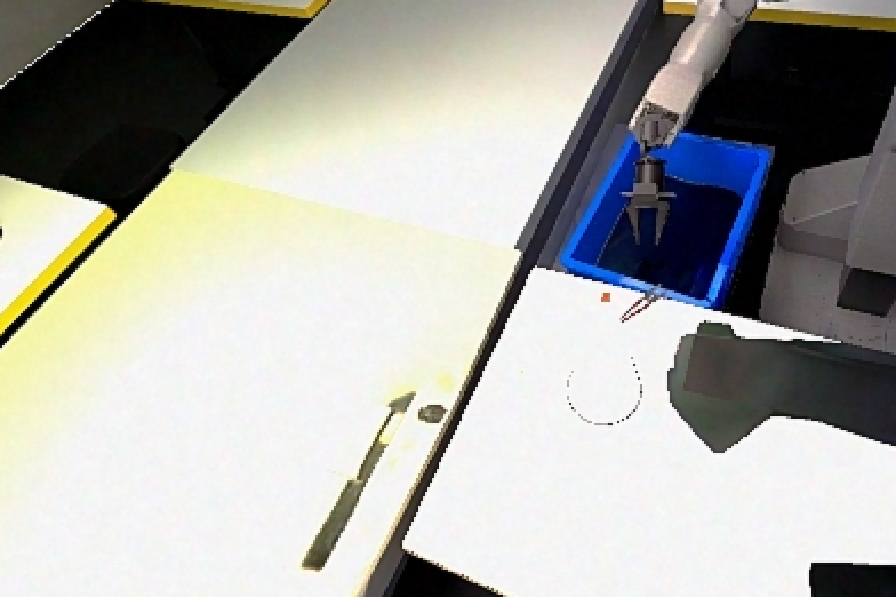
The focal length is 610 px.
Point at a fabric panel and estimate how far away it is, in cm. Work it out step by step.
Position in the image: (785, 389)
Endpoints: (878, 432), (891, 366)
Span in the image = √((891 − 878)² + (432 − 366)²) = 67 px
True span ≈ 11.4 cm
Distance = focal length × true span / span in the image = 610 × 11.4 / 67 = 103.8 cm
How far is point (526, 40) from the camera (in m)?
1.798
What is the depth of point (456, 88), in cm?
171.0
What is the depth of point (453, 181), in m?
1.483
